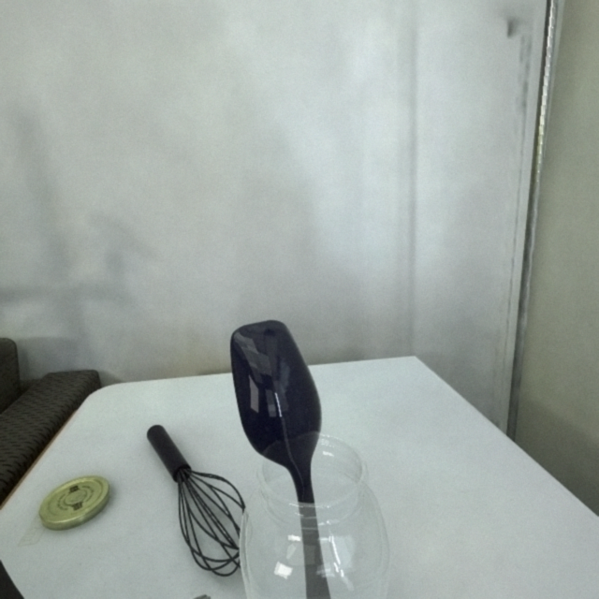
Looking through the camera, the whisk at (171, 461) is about 16.7 inches away.
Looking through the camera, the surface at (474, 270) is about 37.3 inches away.
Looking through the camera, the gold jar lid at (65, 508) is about 15.3 inches away.
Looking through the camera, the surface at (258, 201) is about 32.7 inches away.
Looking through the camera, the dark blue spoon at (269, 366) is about 8.5 inches away.
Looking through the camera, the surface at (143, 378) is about 35.2 inches away.
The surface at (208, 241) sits 32.9 inches from the camera.
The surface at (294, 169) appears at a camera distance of 32.4 inches.
